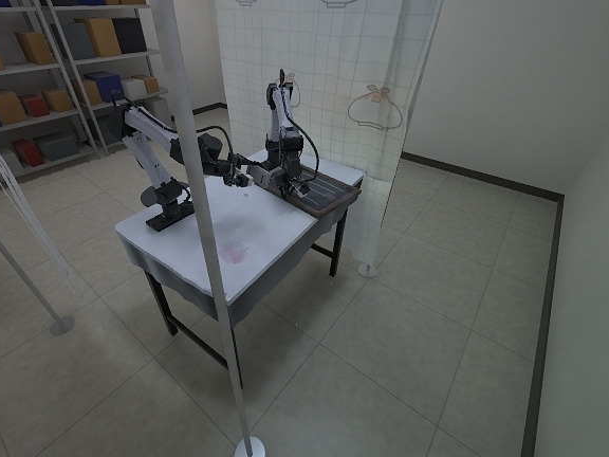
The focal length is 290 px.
### How far do you reckon the surface at (x=283, y=316) is from the surface at (x=274, y=50)? Roughly is fine. Don't use digits.
One hundred forty-two centimetres.

### How far do you reckon the surface at (x=162, y=38) is from the surface at (x=229, y=229)? Roughly is fine. Don't use digits.
Eighty-five centimetres.

### How far do you reckon the surface at (x=360, y=305) is from the surface at (x=104, y=434)? Roughly is fine. Don't use digits.
One hundred thirty-eight centimetres.

### does the surface at (x=274, y=50) exceed 110 centimetres in distance from the camera
Yes.

### What's the range from the camera to the surface at (x=162, y=38)? Roughly is fine. Don't use digits.
Twenty-eight centimetres.

### Estimate depth: the surface at (x=360, y=305). Roughly is fine. Don't use digits.
One hundred seventy-eight centimetres.

### I'd like the distance from the camera to the surface at (x=283, y=316). Roughly is fine. Don't use digits.
One hundred sixty-seven centimetres.

### how far away is the surface at (x=229, y=229) from the camera in this shot
Roughly is fine. Don't use digits.
One hundred ten centimetres.

